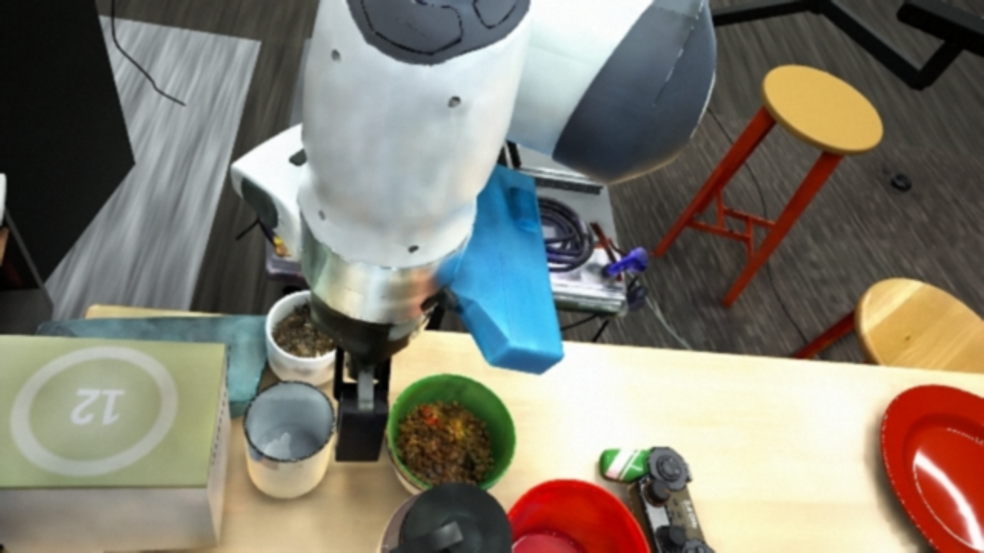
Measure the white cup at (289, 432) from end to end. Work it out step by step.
Physical span ≈ 10.6 cm
Edges: (289, 380), (289, 497)
Span in pixels = 497 − 380 = 117 px
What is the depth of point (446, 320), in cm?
198.2
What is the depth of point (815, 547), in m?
0.73
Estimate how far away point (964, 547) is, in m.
0.77
